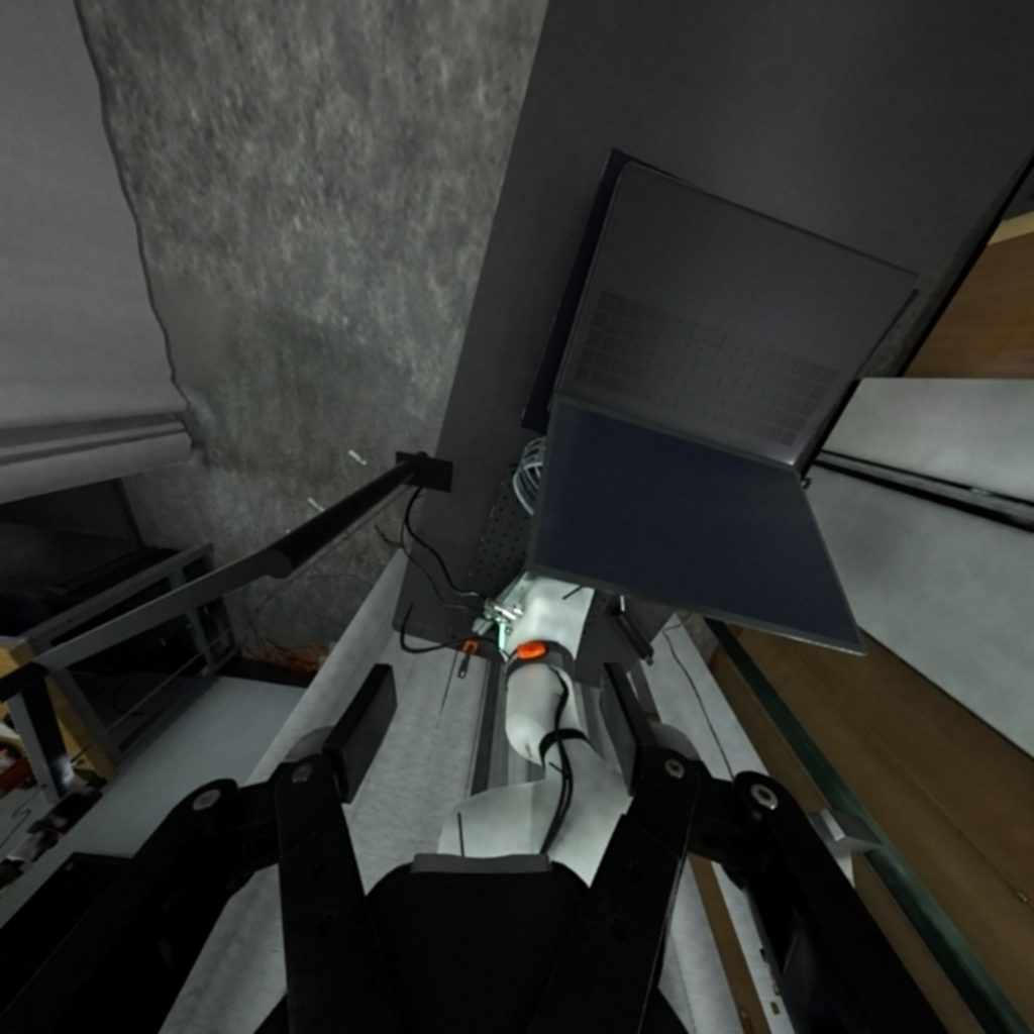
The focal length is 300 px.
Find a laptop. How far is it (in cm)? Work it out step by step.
Location: (654, 518)
Edges: (687, 611), (783, 221)
Size in the image = √((783 - 687)² + (611 - 221)²) = 402 px
Real size ≈ 40.7 cm
Distance from the camera = focal length · real size / size in the image = 300 · 40.7 / 402 = 30.4 cm
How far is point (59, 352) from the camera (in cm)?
106.0
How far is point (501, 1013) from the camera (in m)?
0.048
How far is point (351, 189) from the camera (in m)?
1.142
